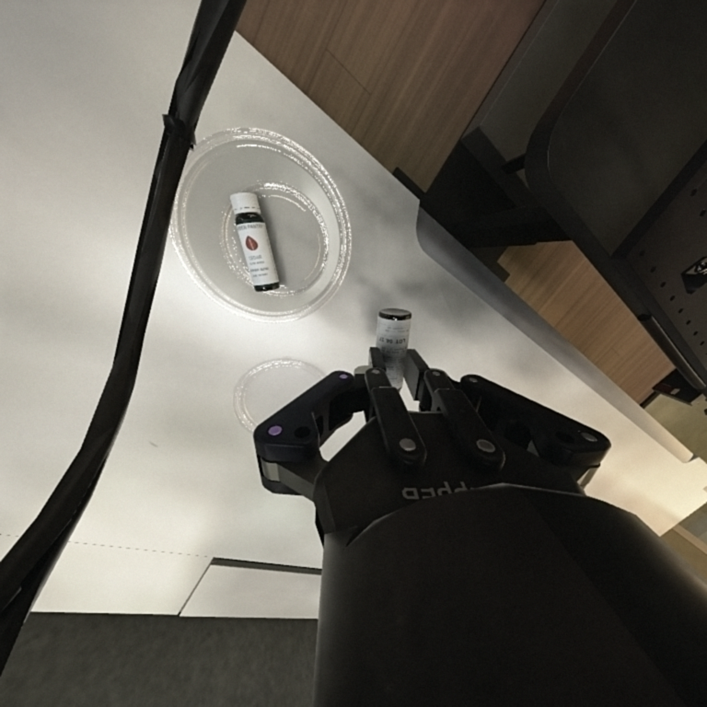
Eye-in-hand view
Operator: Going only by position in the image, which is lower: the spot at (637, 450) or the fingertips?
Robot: the spot at (637, 450)
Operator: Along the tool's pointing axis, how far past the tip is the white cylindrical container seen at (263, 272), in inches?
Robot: 2.4
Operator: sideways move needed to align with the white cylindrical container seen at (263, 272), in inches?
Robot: left by 4.3
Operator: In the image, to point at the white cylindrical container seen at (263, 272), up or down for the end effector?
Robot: up
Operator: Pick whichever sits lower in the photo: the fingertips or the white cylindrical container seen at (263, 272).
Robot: the fingertips
